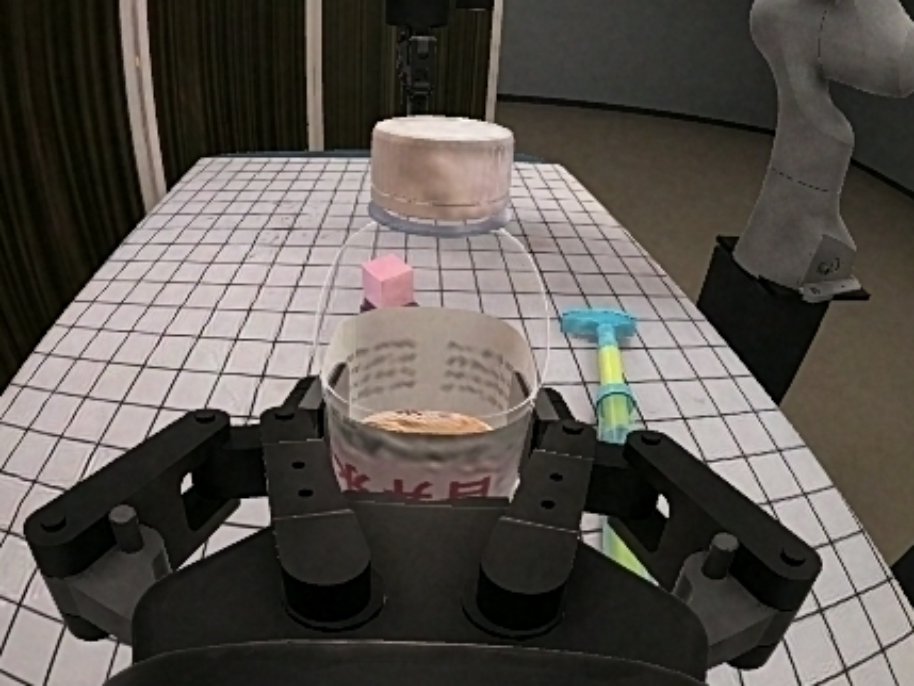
Compared with the jaws, the green tube toy at (614, 414) is off to the right.
Measured in the wrist cam image, the green tube toy at (614, 414)'s vertical distance from the end effector's aim line is nine centimetres down.
Relative to the camera, the green tube toy at (614, 414) sits at a depth of thirty-three centimetres.
